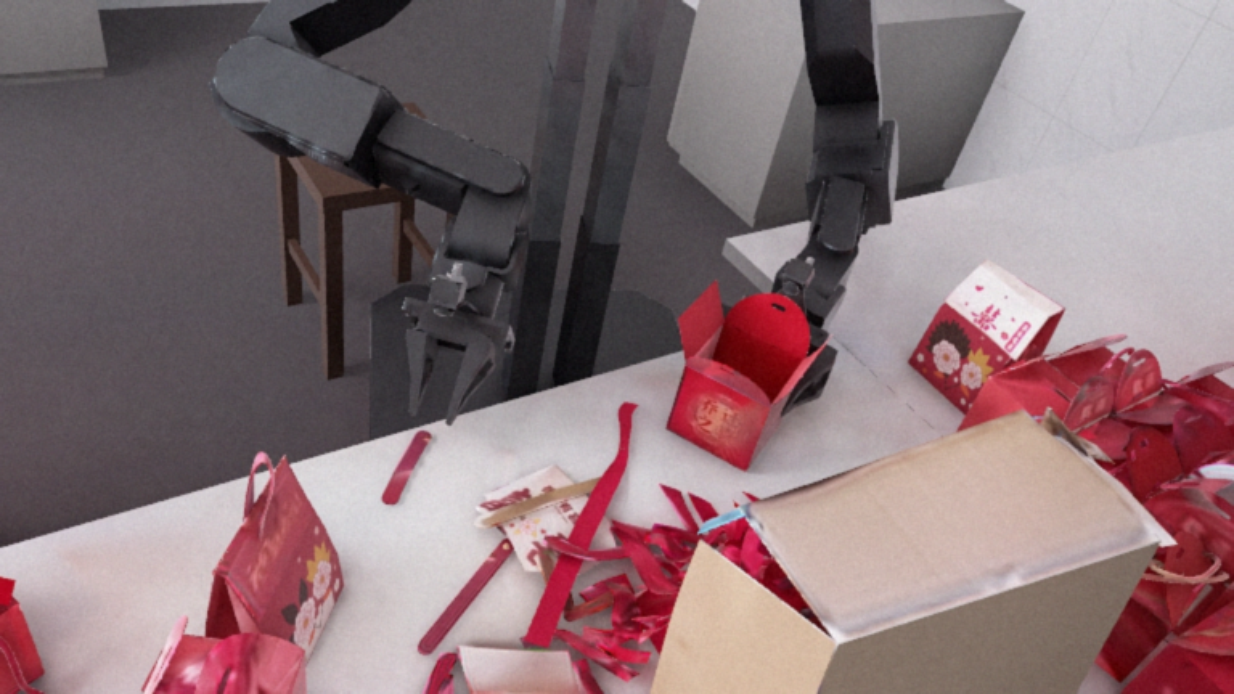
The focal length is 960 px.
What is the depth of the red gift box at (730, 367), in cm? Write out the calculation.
Actual size ≈ 17.4 cm
Edge pixels: (688, 441), (774, 294)
Size in pixels = sqrt((774 - 688)^2 + (441 - 294)^2) = 170 px
Distance = focal length * actual size / size in pixels = 960 * 17.4 / 170 = 98.3 cm
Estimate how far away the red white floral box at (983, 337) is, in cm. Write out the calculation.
Actual size ≈ 16.0 cm
Edge pixels: (936, 388), (1031, 286)
Size in pixels = sqrt((1031 - 936)^2 + (388 - 286)^2) = 139 px
Distance = focal length * actual size / size in pixels = 960 * 16.0 / 139 = 110.5 cm
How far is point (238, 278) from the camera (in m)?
2.19
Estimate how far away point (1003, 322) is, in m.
1.04
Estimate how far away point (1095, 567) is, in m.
0.66
